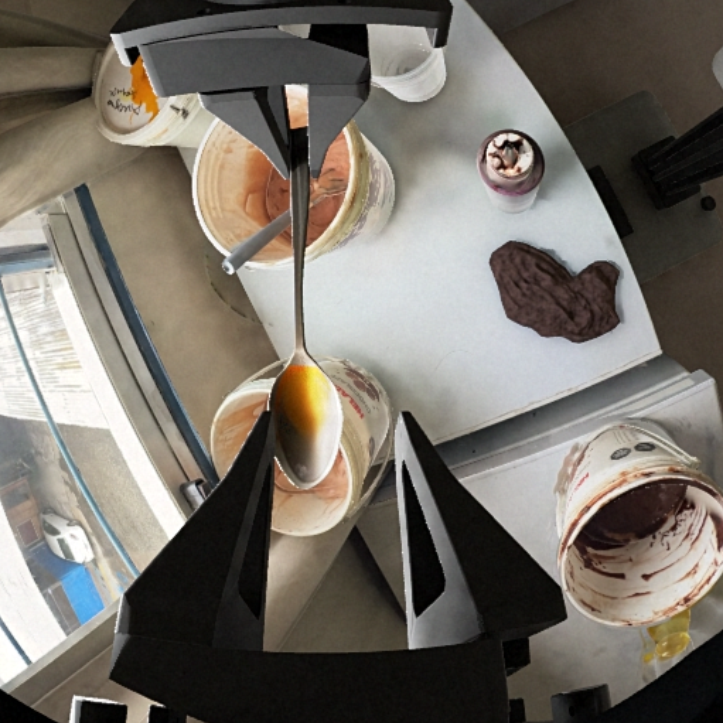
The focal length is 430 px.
Measured from the camera, the metal spoon seen at [304, 409] is twenty centimetres away.
From where the picture was taken, the spatula spoon seen at [242, 251] is about forty-one centimetres away.
When point [686, 457] and point [67, 241] are compared by camera distance, the farther is point [67, 241].
